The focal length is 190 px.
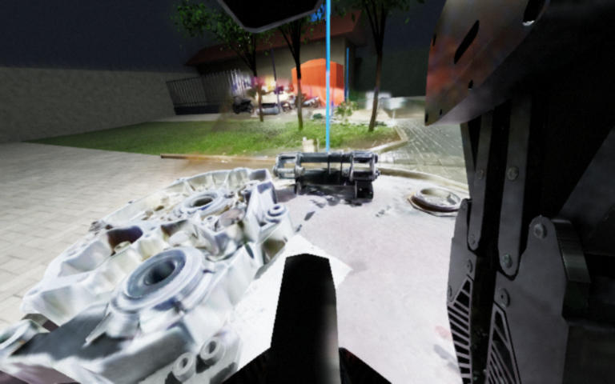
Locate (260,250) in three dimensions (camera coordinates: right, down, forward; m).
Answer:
(-0.046, 0.058, 0.190)

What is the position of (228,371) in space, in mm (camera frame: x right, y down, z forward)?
(-50, 113, 122)

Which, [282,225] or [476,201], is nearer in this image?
[476,201]

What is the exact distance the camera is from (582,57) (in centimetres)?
4.8

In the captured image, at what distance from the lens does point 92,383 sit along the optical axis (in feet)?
0.380

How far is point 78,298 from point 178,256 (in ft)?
0.219

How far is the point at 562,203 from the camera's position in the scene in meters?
0.050

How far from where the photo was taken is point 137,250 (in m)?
0.169

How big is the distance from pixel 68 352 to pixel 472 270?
219mm

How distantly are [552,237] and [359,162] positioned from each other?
31.0cm

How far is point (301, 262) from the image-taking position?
10.6 centimetres

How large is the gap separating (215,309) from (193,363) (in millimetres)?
30

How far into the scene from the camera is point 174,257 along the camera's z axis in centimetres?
15.6

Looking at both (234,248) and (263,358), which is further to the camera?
(234,248)

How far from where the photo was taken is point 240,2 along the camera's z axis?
0.103 meters

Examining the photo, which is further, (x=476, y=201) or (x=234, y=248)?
(x=234, y=248)

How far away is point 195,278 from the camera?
140mm
